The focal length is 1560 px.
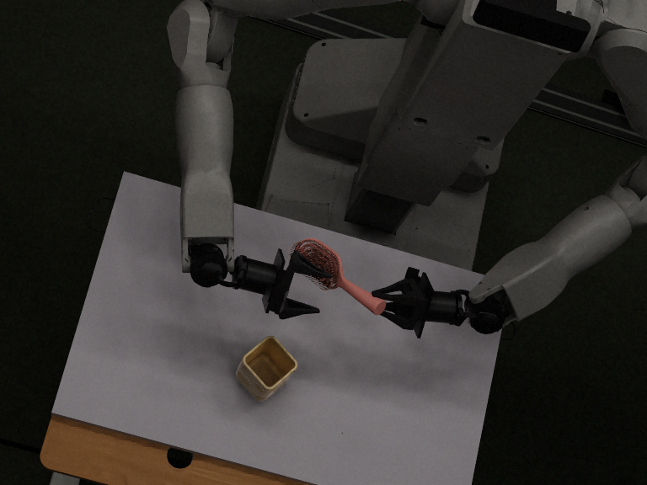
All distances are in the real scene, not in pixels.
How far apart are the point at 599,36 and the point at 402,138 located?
1.771ft

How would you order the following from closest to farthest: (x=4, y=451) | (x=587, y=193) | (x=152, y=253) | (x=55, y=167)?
1. (x=152, y=253)
2. (x=4, y=451)
3. (x=55, y=167)
4. (x=587, y=193)

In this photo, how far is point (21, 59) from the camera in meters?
3.76

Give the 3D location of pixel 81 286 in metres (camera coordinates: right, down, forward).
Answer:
(-0.560, 0.102, 3.605)

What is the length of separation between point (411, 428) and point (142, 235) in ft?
2.09

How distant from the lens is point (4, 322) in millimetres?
3543

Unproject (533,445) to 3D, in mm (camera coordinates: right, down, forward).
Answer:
(498, 482, 3696)

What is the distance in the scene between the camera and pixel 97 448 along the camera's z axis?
2.88m

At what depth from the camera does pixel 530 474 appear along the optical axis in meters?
3.67

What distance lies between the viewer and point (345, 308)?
119.79 inches

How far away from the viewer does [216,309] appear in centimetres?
299.0

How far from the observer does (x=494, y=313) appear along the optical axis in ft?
9.35

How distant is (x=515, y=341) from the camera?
3.77m

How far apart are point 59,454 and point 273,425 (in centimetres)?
40.0

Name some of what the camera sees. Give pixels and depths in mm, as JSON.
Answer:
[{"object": "pink hairbrush", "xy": [378, 307], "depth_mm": 2803}, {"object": "square cup", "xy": [267, 359], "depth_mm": 2972}]

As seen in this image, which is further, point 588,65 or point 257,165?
point 588,65

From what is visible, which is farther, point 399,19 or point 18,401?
point 399,19

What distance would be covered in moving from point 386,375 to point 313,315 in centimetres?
18.2
